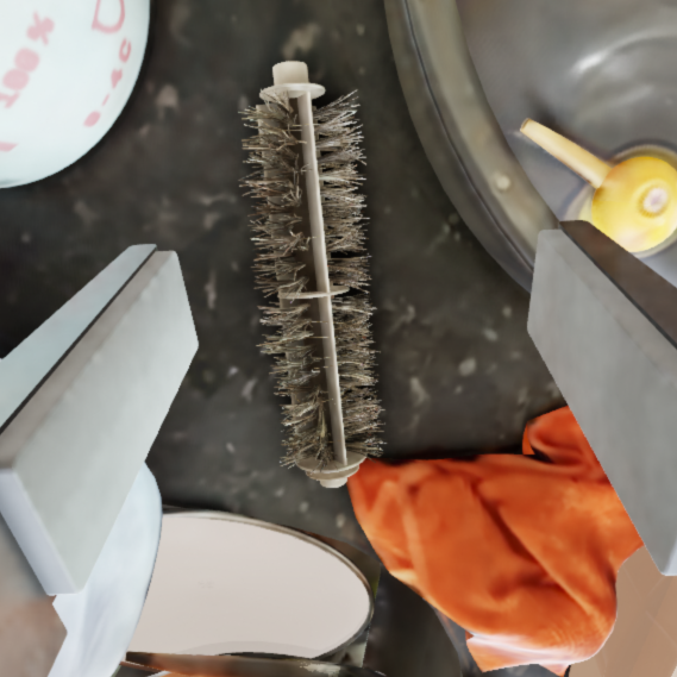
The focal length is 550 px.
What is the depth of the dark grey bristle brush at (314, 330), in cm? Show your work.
True size ≈ 17.0 cm
Opposite edges: (293, 60), (327, 487)
Apparent size = √((327 − 293)² + (487 − 60)²) = 428 px
Depth = focal length × true size ÷ apparent size = 550 × 17.0 ÷ 428 = 21.8 cm
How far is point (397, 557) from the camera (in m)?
0.257
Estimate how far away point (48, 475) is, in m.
0.049
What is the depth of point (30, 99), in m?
0.170
